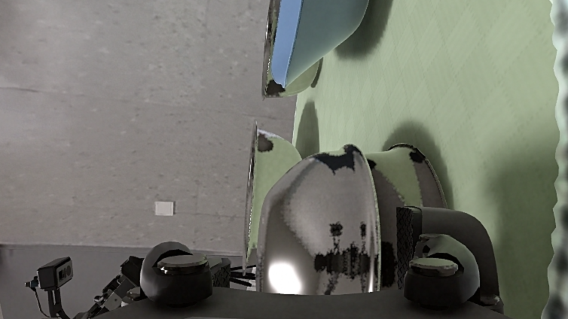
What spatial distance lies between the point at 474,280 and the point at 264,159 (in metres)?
0.424

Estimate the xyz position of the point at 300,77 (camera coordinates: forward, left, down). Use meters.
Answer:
(0.499, -0.022, -0.103)

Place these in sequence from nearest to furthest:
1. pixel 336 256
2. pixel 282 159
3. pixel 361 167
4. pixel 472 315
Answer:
pixel 472 315 < pixel 336 256 < pixel 361 167 < pixel 282 159

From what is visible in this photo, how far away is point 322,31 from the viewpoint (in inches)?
11.09

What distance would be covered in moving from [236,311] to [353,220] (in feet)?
0.392

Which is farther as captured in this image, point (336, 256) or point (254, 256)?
point (254, 256)

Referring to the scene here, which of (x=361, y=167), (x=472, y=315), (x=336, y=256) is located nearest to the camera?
(x=472, y=315)

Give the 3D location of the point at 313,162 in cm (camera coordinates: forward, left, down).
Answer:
(20.9, -1.6, 0.2)

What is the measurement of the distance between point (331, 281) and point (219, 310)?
116 millimetres

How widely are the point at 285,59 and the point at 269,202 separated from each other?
0.242 metres

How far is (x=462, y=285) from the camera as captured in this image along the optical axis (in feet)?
0.207

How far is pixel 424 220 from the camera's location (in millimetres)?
108

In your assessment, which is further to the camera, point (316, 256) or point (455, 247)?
point (316, 256)

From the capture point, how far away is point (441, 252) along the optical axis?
7.1cm

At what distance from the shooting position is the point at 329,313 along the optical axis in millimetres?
63

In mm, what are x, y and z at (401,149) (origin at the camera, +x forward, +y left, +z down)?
(224, -67, -6)

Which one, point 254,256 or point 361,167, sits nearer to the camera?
point 361,167

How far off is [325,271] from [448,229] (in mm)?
79

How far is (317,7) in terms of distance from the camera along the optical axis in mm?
266

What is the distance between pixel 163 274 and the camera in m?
0.067

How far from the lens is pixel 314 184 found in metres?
0.193

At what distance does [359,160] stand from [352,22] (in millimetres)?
156

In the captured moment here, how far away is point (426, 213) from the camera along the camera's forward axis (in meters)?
0.111
